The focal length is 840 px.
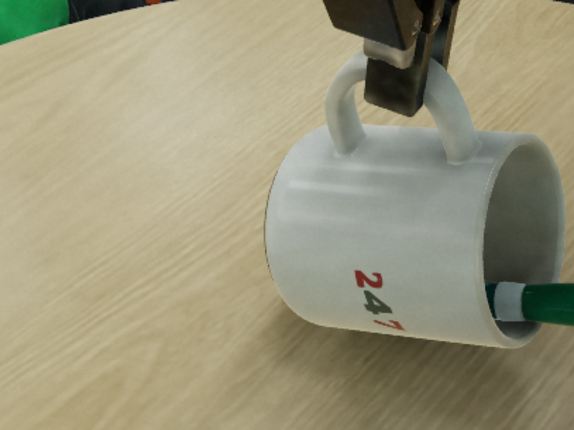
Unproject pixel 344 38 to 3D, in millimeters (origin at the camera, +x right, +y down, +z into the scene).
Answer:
(42, -128, 610)

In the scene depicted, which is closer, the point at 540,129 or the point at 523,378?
the point at 523,378

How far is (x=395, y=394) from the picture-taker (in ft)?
1.31

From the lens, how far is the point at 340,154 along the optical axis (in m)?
0.36

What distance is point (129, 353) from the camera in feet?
1.38

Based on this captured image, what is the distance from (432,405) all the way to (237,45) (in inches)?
12.60

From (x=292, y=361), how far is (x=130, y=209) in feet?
0.48

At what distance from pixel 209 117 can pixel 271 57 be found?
0.256 feet

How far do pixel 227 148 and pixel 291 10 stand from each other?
165mm

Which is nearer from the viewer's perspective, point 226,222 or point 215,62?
point 226,222

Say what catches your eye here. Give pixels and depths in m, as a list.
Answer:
- white mug (387, 213): 0.336 m

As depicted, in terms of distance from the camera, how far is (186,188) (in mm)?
504

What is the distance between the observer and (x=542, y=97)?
552 millimetres

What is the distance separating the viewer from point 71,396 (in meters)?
0.40

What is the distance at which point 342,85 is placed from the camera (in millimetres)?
335

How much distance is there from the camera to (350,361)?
412 mm

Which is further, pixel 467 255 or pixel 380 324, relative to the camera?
pixel 380 324

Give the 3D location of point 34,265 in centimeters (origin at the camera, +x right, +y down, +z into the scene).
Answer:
(-14.1, 2.8, 46.4)
